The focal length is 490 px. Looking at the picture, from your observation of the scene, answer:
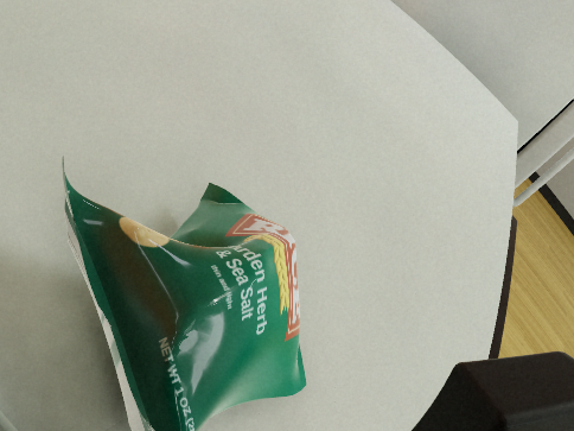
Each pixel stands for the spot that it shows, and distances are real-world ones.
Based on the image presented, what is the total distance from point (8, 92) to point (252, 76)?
0.234 meters

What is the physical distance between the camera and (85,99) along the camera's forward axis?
1.002 ft

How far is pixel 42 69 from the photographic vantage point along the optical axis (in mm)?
299

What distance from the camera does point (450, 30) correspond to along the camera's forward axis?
113.2 centimetres

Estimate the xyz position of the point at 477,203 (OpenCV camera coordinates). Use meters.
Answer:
(0.239, -0.017, 0.581)

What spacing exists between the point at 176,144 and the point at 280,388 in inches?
7.34

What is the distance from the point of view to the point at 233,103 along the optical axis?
40.0 centimetres

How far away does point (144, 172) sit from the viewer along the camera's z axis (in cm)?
29.4

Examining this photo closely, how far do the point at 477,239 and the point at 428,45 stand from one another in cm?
61.3

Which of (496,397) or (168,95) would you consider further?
(168,95)

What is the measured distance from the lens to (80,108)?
11.68 inches

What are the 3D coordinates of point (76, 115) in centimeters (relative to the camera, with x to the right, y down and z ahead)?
(-13.4, -6.7, 29.1)

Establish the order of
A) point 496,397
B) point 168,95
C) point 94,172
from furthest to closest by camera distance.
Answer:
point 168,95
point 94,172
point 496,397

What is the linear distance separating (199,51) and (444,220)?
294 mm

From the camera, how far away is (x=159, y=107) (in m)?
0.343

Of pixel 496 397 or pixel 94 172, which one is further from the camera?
pixel 94 172

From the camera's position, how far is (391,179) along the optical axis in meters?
0.477
